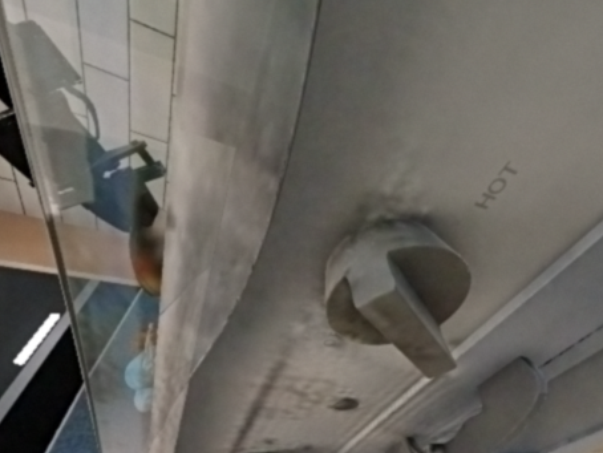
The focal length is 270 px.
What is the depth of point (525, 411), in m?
0.120
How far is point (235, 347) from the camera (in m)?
0.101
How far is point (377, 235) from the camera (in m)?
0.067
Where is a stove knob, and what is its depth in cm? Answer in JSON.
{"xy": [401, 274], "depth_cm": 6.5}
